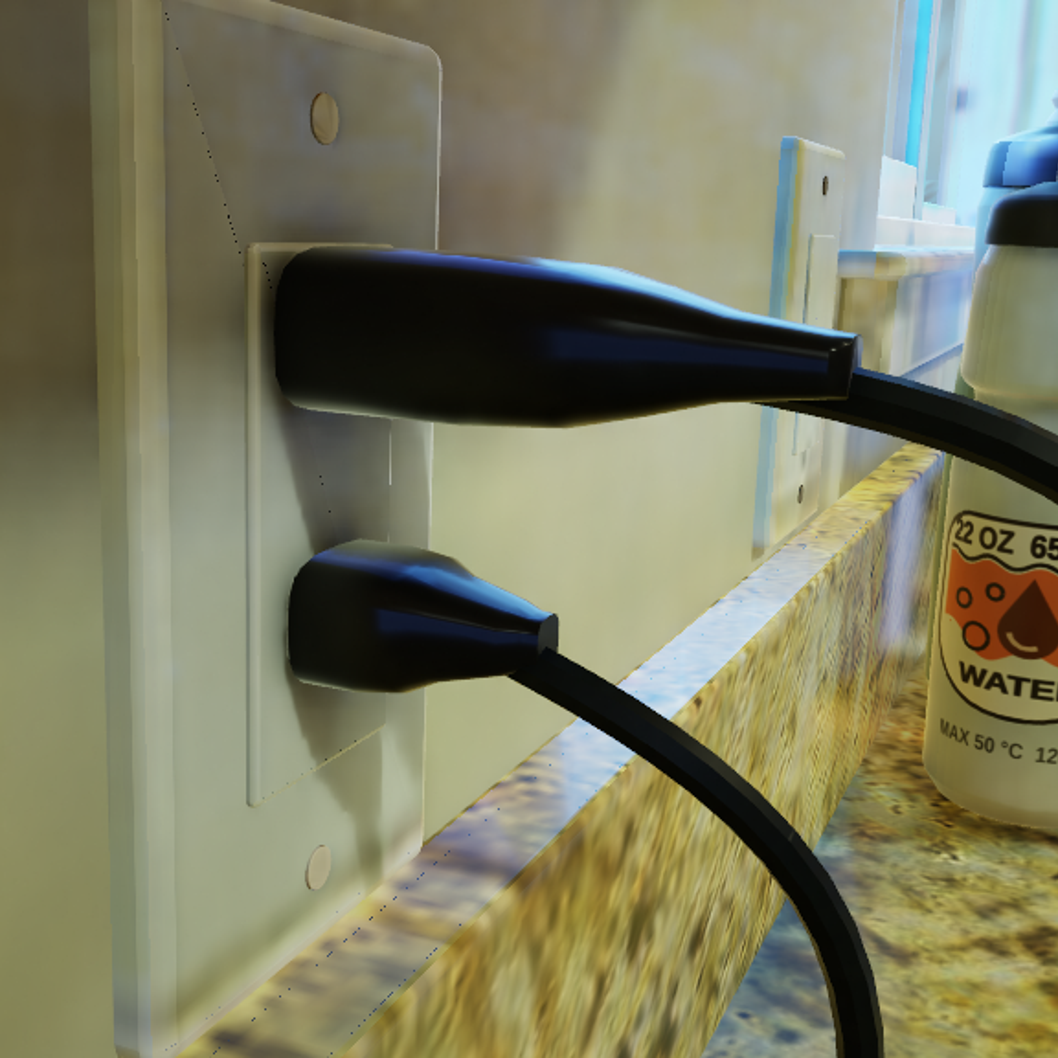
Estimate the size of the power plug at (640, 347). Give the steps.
Physical size ≈ 6.4 cm
Edge pixels: (273, 327), (861, 360)
Size in the image = √((861 − 273)² + (360 − 327)²) = 589 px
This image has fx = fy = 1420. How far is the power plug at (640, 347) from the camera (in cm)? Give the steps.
Distance from the camera = focal length × physical size ÷ size in the image = 1420 × 6.4 ÷ 589 = 15.4 cm
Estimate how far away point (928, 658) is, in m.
0.615
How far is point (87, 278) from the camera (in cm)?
14.4
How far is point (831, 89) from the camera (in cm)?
45.9
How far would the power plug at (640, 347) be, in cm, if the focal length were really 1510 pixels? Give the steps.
Distance from the camera = focal length × physical size ÷ size in the image = 1510 × 6.4 ÷ 589 = 16.4 cm
